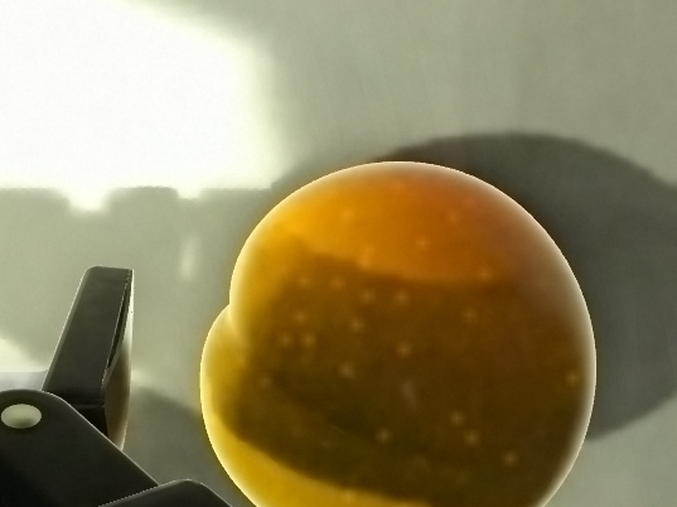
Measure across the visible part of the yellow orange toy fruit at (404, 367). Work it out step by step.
Physical span ≈ 5.3 cm
Edge pixels: (229, 299), (584, 437)
Span in pixels = √((584 - 229)² + (437 - 299)²) = 381 px
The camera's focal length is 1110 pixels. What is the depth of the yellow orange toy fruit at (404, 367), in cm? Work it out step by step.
Depth = focal length · physical span / span in pixels = 1110 · 5.3 / 381 = 15.4 cm
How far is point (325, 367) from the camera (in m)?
0.149
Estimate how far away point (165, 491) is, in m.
0.094
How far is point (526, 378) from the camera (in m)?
0.147
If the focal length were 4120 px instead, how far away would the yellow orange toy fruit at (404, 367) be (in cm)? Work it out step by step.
Depth = focal length · physical span / span in pixels = 4120 · 5.3 / 381 = 57.3 cm
